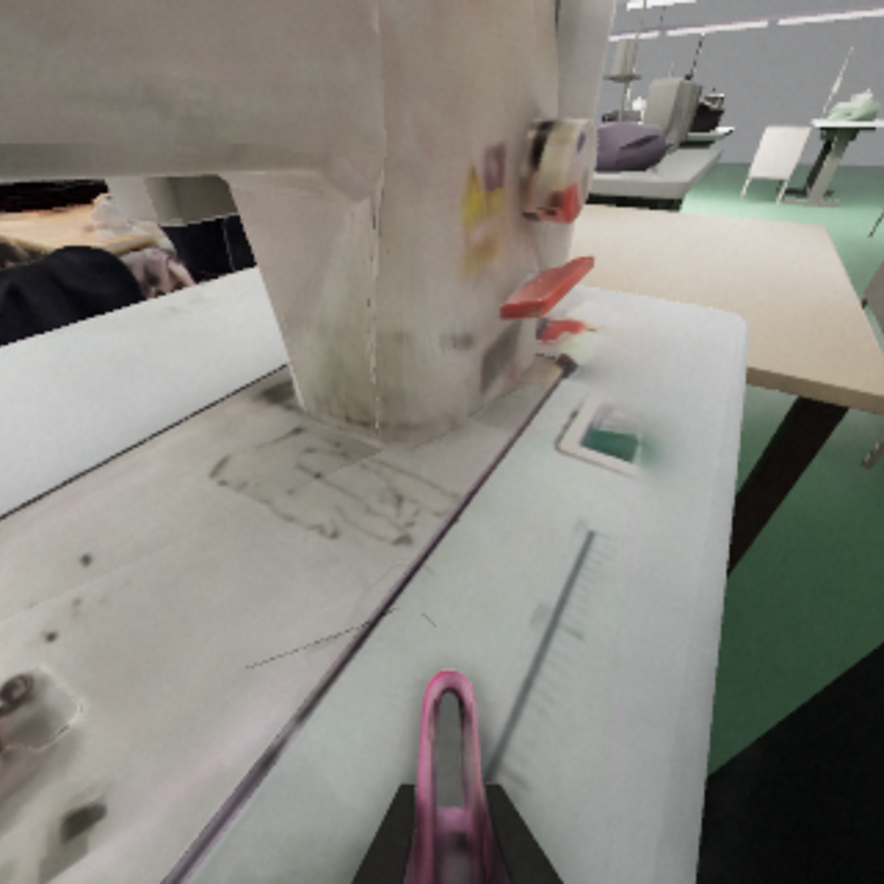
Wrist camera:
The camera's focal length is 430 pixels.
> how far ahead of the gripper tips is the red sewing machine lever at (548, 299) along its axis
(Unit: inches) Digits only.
3.8
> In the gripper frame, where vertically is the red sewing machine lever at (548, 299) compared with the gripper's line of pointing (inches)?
up by 5.8
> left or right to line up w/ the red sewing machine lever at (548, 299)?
right
